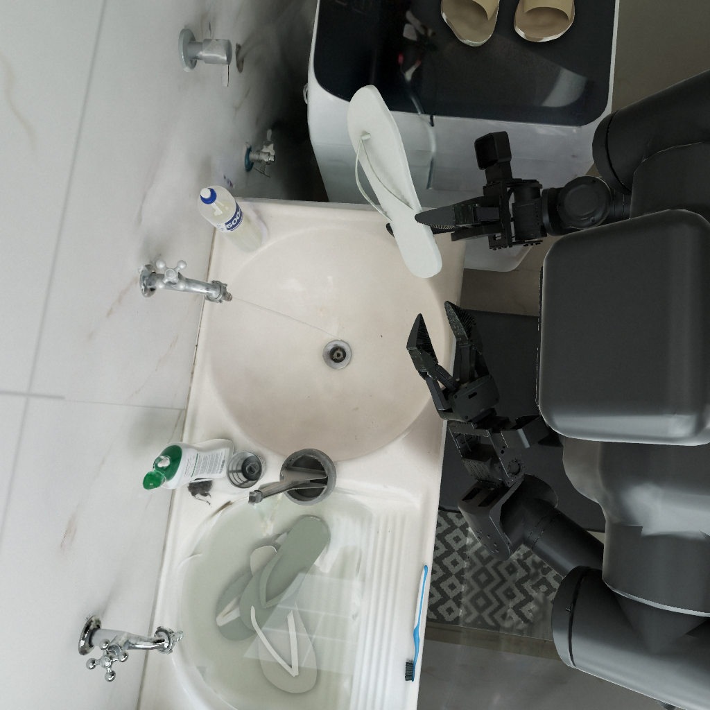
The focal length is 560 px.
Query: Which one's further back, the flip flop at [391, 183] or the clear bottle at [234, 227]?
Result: clear bottle
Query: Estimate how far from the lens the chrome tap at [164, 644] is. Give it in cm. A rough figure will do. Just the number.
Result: 79
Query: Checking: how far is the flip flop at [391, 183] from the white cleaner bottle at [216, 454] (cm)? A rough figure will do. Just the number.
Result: 53
